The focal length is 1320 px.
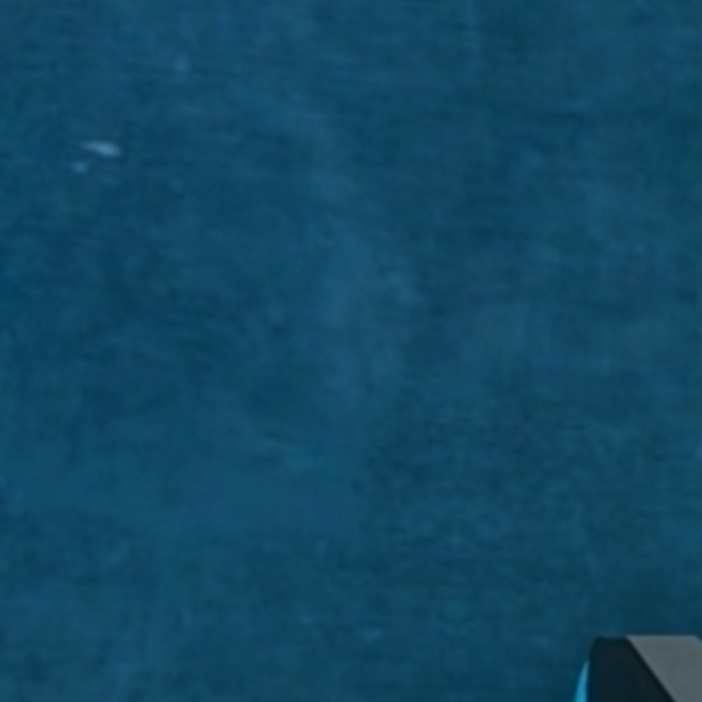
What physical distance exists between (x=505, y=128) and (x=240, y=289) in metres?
0.083

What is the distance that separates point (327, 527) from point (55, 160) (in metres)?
0.117

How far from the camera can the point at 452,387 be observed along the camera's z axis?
13.06 inches

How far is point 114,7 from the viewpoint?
0.351 meters

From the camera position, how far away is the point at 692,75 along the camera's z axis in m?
0.361

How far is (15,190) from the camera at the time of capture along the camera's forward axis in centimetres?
33.4

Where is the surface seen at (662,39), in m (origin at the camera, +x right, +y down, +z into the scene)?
(0.084, -0.084, 0.364)

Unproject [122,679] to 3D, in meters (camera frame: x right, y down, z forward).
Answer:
(-0.053, 0.075, 0.305)

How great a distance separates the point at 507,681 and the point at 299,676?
0.156 feet

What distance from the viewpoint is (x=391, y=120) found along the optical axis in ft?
1.147

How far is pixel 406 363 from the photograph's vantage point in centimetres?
33.2

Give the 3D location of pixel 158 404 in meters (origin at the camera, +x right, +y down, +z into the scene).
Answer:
(-0.047, 0.013, 0.323)

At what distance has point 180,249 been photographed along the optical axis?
0.334 metres

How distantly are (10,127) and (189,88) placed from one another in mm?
48

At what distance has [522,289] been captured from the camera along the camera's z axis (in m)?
0.340

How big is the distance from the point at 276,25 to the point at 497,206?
0.253ft

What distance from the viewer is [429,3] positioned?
360mm
